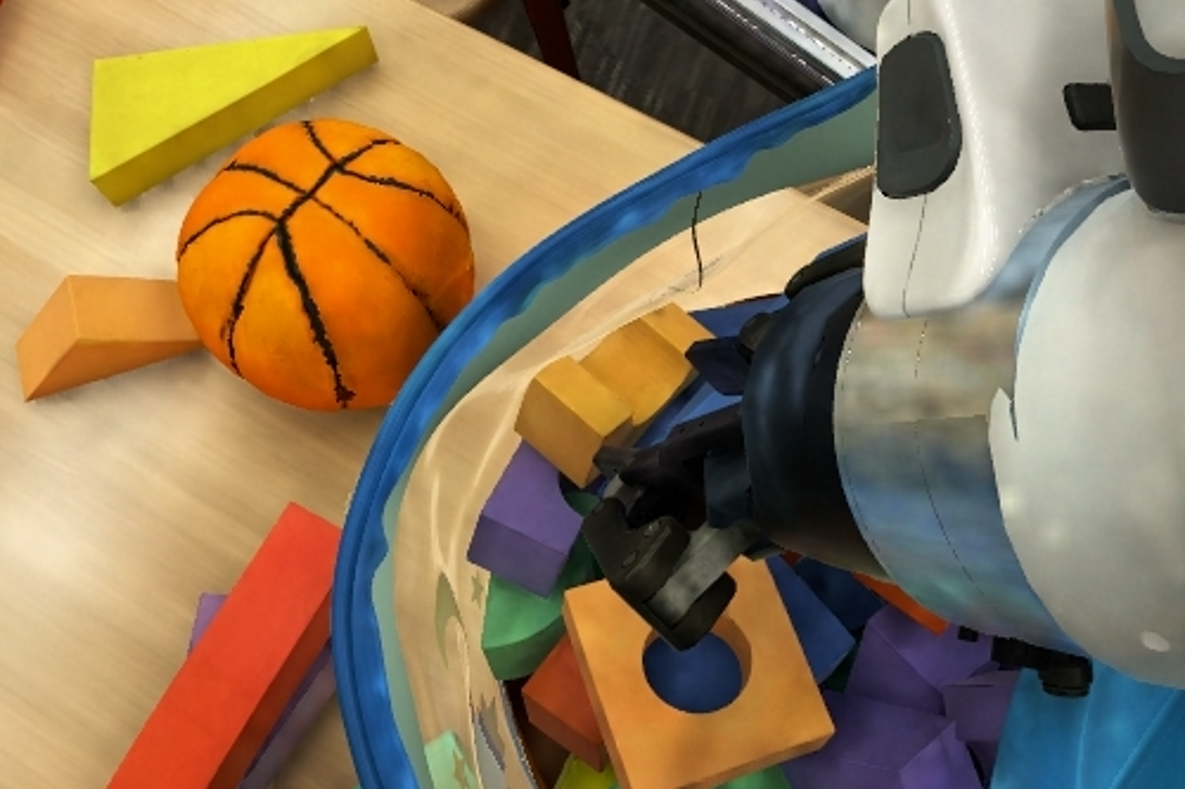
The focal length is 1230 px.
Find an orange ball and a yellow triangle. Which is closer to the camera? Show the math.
Orange ball: at (347, 290), depth ≈ 53.1 cm
Yellow triangle: at (150, 112), depth ≈ 64.8 cm
Depths: 53.1 < 64.8
Closer: orange ball
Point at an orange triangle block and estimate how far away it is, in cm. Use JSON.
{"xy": [114, 321], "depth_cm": 59.6}
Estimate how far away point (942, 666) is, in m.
0.447
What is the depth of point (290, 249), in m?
0.529
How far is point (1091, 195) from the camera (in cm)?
20.5
